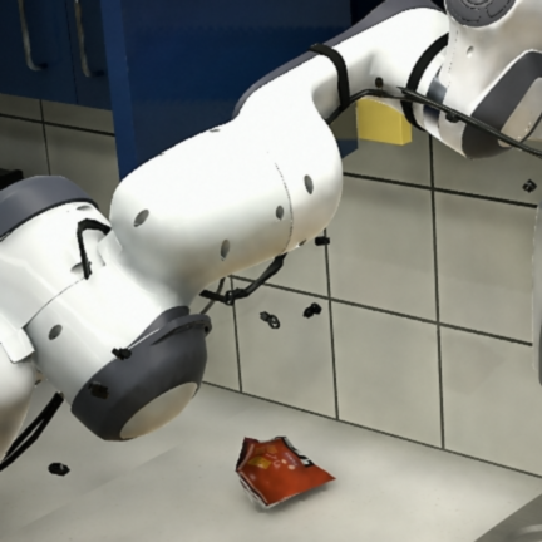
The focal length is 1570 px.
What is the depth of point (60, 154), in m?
2.624
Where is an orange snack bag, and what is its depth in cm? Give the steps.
Position in the image: (286, 474)
Endpoints: (269, 439), (294, 495)
Apparent span = sqrt((294 - 269)^2 + (495 - 439)^2) = 61 px
Actual span ≈ 8.8 cm
Distance from the camera = focal length * actual span / apparent span = 1570 * 8.8 / 61 = 226.5 cm
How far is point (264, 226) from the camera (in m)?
1.164
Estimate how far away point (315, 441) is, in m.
2.369
